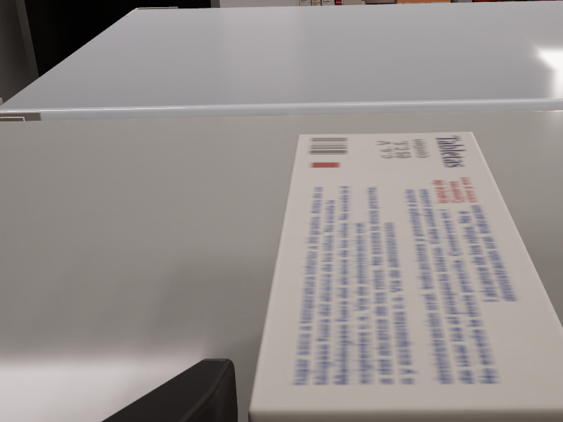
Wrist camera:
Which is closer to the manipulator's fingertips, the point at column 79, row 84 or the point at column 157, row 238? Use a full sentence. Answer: Looking at the point at column 79, row 84 and the point at column 157, row 238, the one closer to the robot's fingers is the point at column 157, row 238.
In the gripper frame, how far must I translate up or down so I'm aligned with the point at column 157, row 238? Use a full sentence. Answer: The up/down move of the end effector in its own frame that lines it up with the point at column 157, row 238 is 2.8 cm down.
